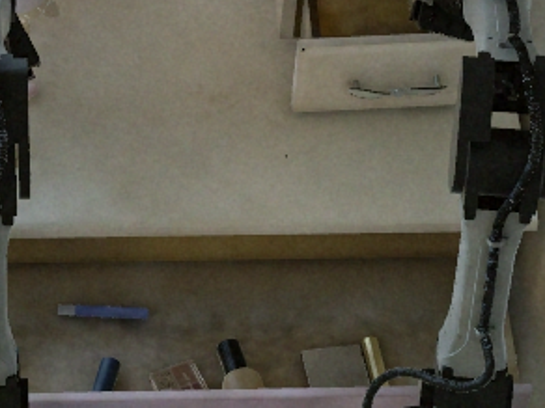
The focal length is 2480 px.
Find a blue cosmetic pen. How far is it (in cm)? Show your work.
Pixel: (125, 313)
Endpoints: (58, 309), (147, 313)
Apparent span = sqrt((147 - 58)^2 + (313 - 309)^2) = 89 px
Physical span ≈ 9.8 cm
Distance = focal length * physical span / apparent span = 2480 * 9.8 / 89 = 273.1 cm
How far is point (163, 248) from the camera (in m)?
2.768
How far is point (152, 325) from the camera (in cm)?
272.4
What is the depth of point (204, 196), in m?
2.684
